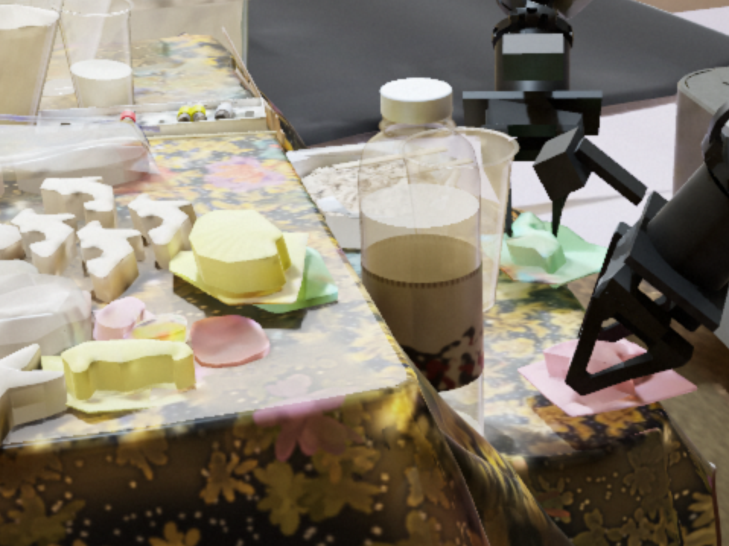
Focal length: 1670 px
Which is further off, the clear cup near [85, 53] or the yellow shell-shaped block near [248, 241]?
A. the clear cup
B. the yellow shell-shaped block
A

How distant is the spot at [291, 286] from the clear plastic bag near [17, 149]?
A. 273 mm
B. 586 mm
A

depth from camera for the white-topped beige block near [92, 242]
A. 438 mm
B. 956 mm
B

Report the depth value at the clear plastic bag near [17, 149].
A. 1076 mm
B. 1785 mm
A

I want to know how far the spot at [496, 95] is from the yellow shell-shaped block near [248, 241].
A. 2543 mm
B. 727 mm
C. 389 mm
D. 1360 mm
C

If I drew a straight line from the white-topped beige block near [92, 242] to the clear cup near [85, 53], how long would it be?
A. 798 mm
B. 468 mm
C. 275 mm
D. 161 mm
C

